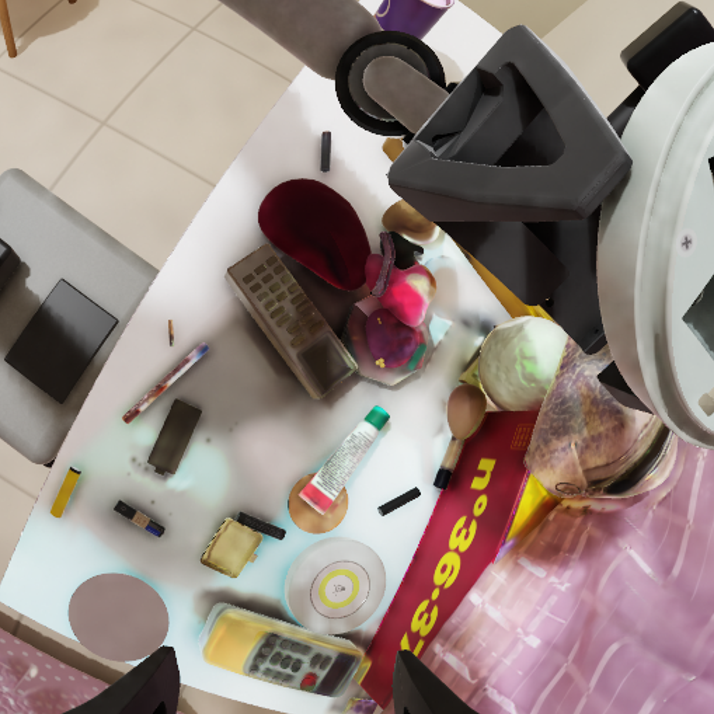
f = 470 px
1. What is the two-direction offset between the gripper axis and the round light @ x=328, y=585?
Right by 1.0 inches, then down by 6.4 inches
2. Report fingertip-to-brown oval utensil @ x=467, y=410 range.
Around 14.1 inches
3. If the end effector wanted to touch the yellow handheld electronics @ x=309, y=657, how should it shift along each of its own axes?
Right by 0.4 inches, then down by 8.8 inches, then forward by 8.4 inches
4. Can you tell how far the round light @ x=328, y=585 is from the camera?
Around 14.3 inches
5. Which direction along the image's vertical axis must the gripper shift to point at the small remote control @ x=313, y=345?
Up
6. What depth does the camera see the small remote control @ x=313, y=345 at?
Around 15.6 inches
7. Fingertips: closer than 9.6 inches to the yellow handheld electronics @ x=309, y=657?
Nope
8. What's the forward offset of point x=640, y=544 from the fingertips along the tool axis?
Around 6.1 inches
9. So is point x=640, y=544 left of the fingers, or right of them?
Right
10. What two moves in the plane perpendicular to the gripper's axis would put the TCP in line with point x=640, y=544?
Right by 10.0 inches, then down by 3.7 inches
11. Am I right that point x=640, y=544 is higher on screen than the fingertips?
Yep
